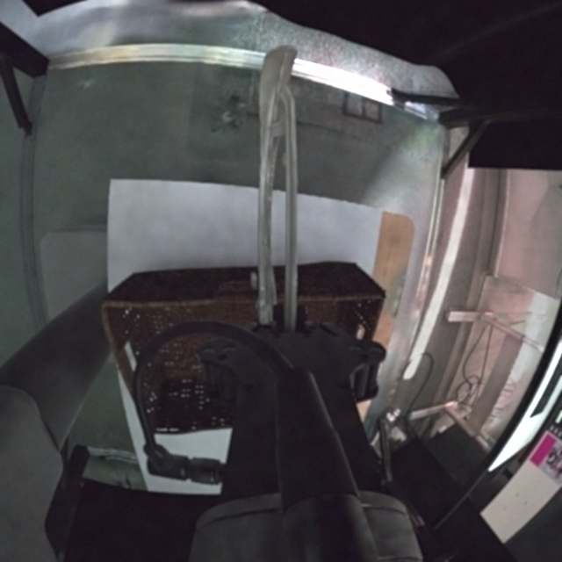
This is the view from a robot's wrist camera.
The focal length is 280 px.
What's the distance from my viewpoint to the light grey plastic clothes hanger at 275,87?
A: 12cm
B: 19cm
B: 19cm

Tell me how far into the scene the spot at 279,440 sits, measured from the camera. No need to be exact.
3cm.

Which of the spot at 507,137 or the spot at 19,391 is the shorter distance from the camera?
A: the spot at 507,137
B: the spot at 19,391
B: the spot at 19,391

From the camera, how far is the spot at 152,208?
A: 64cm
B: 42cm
B: 42cm

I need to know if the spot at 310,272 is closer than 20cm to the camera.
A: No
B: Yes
A: No

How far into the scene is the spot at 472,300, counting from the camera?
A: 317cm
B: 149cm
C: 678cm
B: 149cm

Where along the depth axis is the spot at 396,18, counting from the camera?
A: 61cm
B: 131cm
A: 61cm

